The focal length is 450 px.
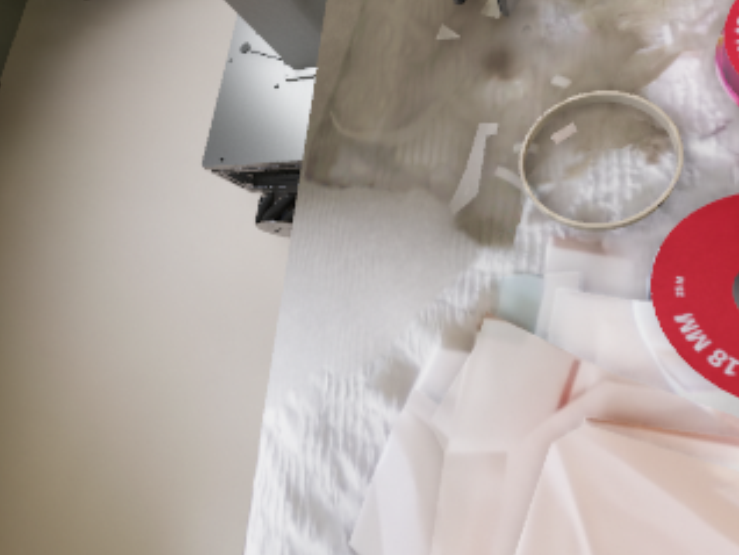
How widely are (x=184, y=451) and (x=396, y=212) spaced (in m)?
1.214

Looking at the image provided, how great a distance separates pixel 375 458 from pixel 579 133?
0.715ft

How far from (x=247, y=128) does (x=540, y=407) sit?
91.2cm

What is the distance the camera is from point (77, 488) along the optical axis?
1.413 meters

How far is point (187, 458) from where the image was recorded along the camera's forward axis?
1261 mm

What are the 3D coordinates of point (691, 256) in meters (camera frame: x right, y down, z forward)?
(0.145, -0.011, 0.196)

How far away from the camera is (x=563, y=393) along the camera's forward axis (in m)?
0.214

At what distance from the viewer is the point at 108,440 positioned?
139.9 centimetres

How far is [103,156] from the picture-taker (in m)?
1.703

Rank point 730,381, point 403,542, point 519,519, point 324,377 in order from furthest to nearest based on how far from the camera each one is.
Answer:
1. point 324,377
2. point 403,542
3. point 519,519
4. point 730,381

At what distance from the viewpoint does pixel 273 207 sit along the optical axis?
105.3cm

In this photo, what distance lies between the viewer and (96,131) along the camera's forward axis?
1.759 metres

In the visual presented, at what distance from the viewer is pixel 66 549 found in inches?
54.58

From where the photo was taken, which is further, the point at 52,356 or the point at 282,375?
the point at 52,356

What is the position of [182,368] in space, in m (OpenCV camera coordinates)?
(-0.532, 0.245, 1.328)

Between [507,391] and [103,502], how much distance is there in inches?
59.32

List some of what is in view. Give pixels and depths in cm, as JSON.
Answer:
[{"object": "thin beige ring", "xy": [675, 133], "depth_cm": 21.4}, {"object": "wrapping sheet", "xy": [414, 470], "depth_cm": 24.3}]

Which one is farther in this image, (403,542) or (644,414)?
(403,542)
